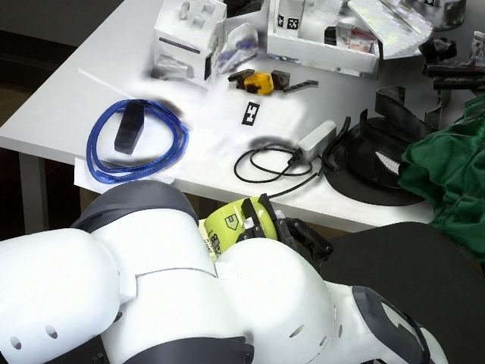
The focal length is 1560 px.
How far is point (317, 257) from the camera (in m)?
1.85
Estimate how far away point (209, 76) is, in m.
2.50
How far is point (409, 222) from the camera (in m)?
2.19
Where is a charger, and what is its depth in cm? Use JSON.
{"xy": [318, 137], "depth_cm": 235.5}
